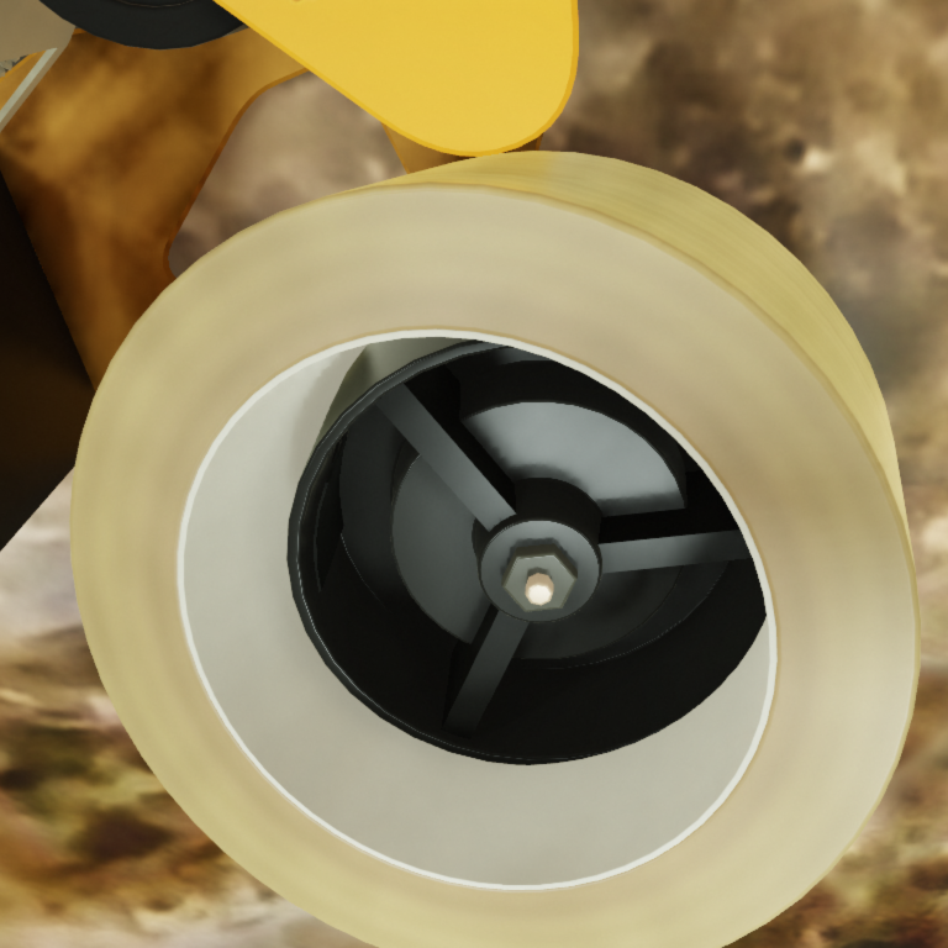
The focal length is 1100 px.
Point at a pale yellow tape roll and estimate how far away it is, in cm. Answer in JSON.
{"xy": [737, 317], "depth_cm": 11.7}
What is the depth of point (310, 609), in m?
0.16
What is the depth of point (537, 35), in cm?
11.8
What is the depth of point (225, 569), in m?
0.15
